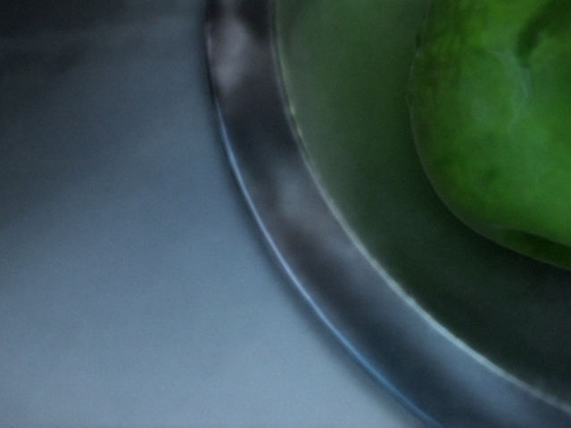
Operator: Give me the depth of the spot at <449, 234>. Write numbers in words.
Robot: six inches
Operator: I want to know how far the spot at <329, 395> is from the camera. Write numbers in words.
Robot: four inches
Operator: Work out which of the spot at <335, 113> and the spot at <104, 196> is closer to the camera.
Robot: the spot at <104, 196>
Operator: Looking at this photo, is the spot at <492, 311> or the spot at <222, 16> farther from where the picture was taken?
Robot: the spot at <492, 311>
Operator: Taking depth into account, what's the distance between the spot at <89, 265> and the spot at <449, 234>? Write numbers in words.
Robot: three inches
